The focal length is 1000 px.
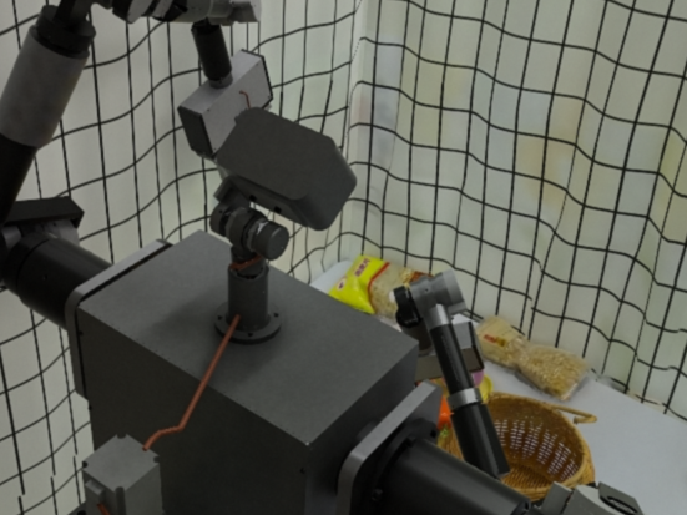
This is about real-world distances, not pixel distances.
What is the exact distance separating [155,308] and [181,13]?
0.338m

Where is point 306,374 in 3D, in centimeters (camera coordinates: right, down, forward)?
(-3.5, 11.1, 94.4)

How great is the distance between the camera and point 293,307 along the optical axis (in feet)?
3.361

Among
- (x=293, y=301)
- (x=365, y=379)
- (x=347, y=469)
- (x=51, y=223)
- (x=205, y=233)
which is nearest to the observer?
(x=347, y=469)

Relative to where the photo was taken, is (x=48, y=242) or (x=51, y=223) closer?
(x=48, y=242)

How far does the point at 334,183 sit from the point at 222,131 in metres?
0.589

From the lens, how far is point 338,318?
3.327ft

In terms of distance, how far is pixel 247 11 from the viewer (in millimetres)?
1335

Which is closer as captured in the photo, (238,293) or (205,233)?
(238,293)

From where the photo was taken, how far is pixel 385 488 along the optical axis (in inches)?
36.39

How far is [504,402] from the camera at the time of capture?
5.312ft

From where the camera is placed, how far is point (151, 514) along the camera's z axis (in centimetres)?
94.1

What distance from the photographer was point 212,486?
100.6 centimetres

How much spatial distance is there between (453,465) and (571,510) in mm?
117

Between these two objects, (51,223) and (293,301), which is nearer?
(293,301)

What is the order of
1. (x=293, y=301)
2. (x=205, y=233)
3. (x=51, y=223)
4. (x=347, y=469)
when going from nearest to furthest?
(x=347, y=469)
(x=293, y=301)
(x=205, y=233)
(x=51, y=223)

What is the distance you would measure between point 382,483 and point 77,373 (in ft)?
1.254

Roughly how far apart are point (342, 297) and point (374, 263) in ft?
0.354

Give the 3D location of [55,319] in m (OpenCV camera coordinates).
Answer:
(-0.329, 0.071, 1.142)

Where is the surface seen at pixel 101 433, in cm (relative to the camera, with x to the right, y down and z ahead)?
(-26.6, 19.3, 109.9)

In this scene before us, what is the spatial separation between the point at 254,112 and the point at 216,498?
15.32 inches

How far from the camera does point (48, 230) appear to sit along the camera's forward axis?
1.235 m

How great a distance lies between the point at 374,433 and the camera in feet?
2.992
